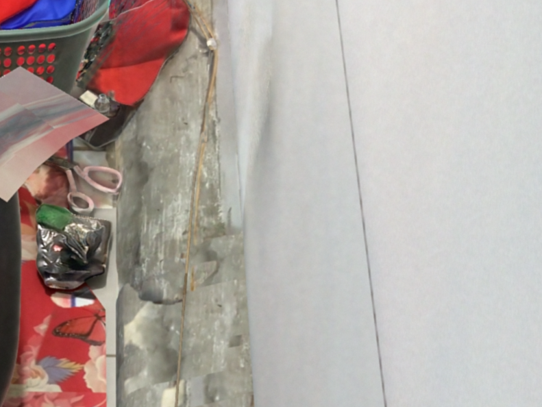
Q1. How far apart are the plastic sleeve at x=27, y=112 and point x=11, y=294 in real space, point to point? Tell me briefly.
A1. approx 1.0 feet

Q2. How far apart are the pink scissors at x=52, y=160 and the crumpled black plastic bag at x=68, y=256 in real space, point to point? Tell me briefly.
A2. approx 0.6 feet

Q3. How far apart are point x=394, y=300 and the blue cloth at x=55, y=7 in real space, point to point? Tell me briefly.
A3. approx 4.9 feet

